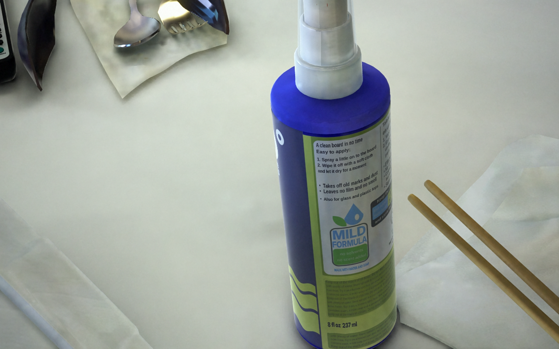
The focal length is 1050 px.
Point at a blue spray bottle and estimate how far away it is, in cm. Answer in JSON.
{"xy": [329, 197], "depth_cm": 44.0}
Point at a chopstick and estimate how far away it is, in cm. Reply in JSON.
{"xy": [550, 329], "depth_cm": 41.1}
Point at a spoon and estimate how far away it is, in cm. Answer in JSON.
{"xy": [142, 26], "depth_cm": 76.3}
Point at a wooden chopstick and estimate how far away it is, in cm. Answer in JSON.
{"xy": [494, 247], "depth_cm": 42.8}
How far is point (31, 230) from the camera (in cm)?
44.9
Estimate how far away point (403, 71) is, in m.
0.69
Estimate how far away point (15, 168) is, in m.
0.65
